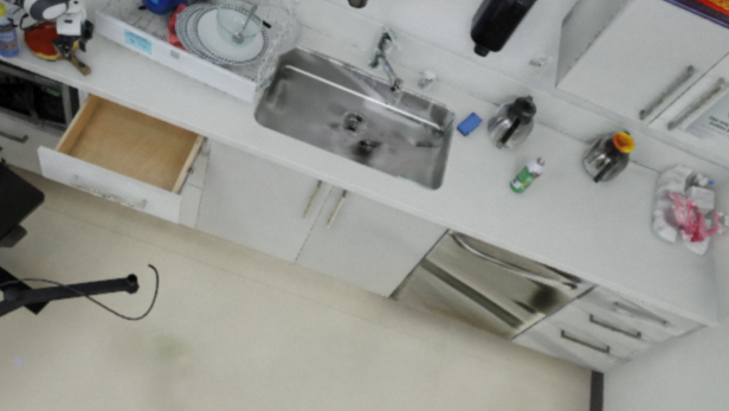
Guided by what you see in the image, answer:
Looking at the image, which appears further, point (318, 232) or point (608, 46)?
point (318, 232)

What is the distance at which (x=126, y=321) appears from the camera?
8.933 ft

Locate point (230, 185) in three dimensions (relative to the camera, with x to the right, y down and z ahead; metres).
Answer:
(-0.507, -0.075, 2.550)

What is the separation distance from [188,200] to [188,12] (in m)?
0.753

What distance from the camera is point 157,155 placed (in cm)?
233.8

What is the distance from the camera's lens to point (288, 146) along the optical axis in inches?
91.18

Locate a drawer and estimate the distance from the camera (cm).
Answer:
[587, 294], 255.5 cm

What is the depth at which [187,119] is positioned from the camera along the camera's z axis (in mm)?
2250

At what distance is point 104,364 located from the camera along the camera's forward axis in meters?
2.622

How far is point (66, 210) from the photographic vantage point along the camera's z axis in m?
2.873

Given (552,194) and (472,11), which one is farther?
(552,194)

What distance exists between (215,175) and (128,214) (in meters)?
0.655

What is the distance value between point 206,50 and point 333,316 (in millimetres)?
1306

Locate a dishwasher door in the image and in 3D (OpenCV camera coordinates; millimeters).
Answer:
[500, 295], at (556, 370, 2744)

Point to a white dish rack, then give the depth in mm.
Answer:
(134, 37), 2217 mm

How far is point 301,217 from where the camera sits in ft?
8.621

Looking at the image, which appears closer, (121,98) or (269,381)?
(121,98)

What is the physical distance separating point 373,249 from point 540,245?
0.658m

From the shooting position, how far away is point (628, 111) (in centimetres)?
216.6

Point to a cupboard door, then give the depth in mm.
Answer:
(651, 53), 1961 mm

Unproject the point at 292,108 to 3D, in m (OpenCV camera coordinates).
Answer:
(-0.272, -0.369, 2.571)
